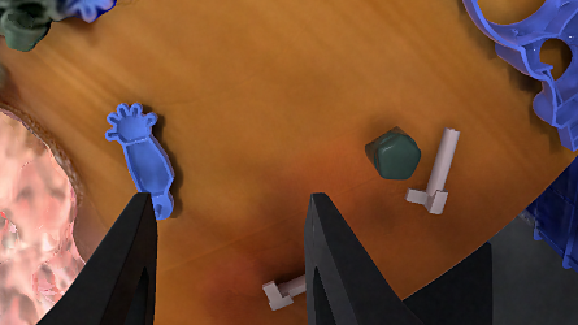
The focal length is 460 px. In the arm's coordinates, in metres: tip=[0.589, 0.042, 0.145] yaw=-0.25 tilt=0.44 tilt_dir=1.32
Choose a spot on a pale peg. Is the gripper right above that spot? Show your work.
Pale peg: at (434, 199)
Going straight down, the gripper lands at: (231, 121)
Gap right in the picture ≈ 0.076 m
Gap up in the picture ≈ -0.027 m
Picture right, in the arm's axes = (cos(yaw), sin(yaw)) = (cos(-0.25), sin(-0.25)) = (0.969, -0.247)
Picture up, in the arm's axes = (-sin(yaw), cos(yaw)) = (0.247, 0.969)
Move = gap right × picture right + gap up × picture up = 0.076 × (0.969, -0.247) + (-0.027) × (0.247, 0.969) = (0.067, -0.045) m
Target = tip + move = (0.589, 0.042) + (0.067, -0.045) = (0.656, -0.003) m
Length of the move = √(0.067² + (-0.045)²) = 0.081 m
Lined up (within 0.02 m)? 0.081 ≥ 0.02, so no
